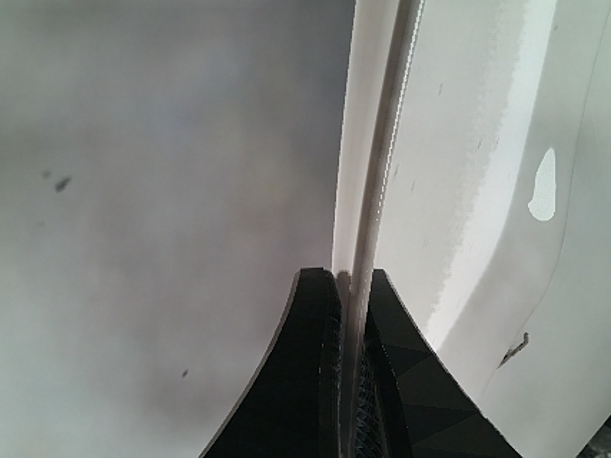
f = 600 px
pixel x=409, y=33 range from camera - 0.063 m
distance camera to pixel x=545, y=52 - 0.242 m
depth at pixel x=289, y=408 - 0.071 m
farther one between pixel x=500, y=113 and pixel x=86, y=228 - pixel x=500, y=113
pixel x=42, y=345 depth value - 0.149 m
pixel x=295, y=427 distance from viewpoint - 0.068 m
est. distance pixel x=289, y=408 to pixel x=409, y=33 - 0.044 m
